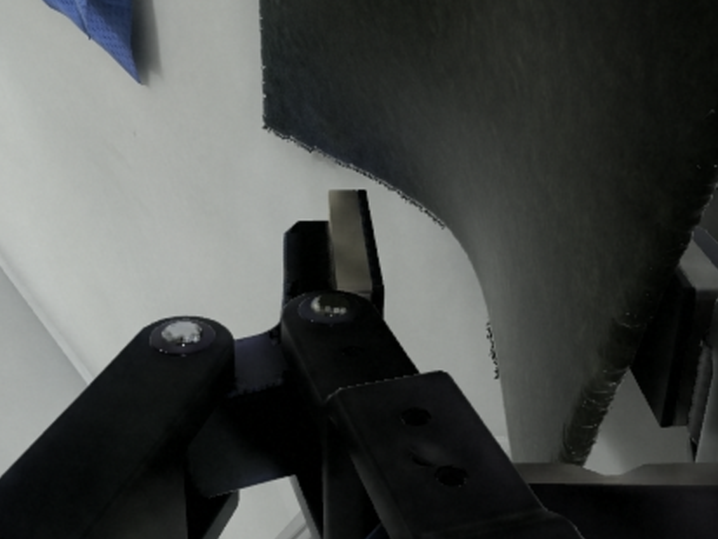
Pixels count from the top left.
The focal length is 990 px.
[INFO] nearer of the spot at x=713, y=414 and the black cloth @ x=468, y=77: spot at x=713, y=414
[INFO] nearest to cam (the spot at x=546, y=529|the spot at x=444, y=378): spot at x=546, y=529
[INFO] d(the black cloth @ x=468, y=77, the spot at x=136, y=357) (centimetres): 9.8
[INFO] the spot at x=618, y=445 depth (from camera) (centimetres): 23.0
[INFO] viewer distance to the spot at x=261, y=510 (centimetres): 51.8
[INFO] the spot at x=713, y=414 distance from the spot at x=618, y=445 (centimetres): 11.3
[INFO] far object the spot at x=136, y=357 vs the spot at x=176, y=263: spot at x=176, y=263
